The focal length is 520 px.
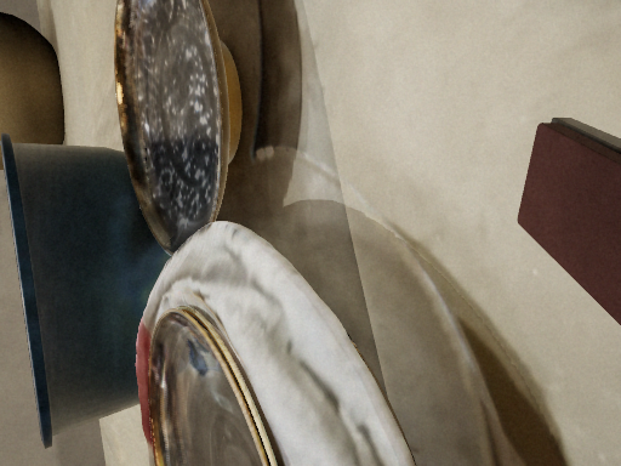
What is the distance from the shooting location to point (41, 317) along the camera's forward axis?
556mm

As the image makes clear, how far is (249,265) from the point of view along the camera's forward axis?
33.4 cm

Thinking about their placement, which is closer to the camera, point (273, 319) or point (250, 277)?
point (273, 319)

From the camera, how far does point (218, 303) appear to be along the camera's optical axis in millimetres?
338

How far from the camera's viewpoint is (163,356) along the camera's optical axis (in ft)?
1.603

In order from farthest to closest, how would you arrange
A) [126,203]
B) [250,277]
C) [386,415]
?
[126,203] > [250,277] > [386,415]

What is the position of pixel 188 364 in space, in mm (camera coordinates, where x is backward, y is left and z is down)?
(-465, 108, 117)

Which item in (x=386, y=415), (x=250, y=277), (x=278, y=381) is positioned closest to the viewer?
(x=386, y=415)

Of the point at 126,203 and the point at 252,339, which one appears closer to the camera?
the point at 252,339

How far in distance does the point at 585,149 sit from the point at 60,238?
1.944ft

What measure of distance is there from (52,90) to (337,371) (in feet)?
5.852

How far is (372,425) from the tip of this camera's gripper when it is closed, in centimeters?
18.8

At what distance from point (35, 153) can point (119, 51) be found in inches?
6.52

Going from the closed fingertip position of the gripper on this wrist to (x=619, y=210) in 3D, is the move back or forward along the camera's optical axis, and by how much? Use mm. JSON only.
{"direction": "back", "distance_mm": 23}

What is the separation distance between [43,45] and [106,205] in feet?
4.521

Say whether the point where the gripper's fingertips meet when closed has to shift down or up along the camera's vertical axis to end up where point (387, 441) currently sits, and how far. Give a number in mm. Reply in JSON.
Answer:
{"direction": "down", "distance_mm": 107}

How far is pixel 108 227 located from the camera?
60.9 centimetres

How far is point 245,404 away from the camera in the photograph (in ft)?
0.977

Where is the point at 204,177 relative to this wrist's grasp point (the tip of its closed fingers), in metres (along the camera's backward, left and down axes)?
(-0.424, 0.097, -0.044)

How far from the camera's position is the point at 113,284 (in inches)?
23.54

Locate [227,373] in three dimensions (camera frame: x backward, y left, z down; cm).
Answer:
(-31.3, 5.0, 8.4)

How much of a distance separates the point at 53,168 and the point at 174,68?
0.208 meters

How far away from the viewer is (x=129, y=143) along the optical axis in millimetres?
646

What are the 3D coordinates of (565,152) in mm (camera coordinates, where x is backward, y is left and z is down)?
(-82, -40, -13)

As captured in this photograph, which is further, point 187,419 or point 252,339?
point 187,419

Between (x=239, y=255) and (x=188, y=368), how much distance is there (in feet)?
0.567

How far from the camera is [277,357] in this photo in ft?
0.948
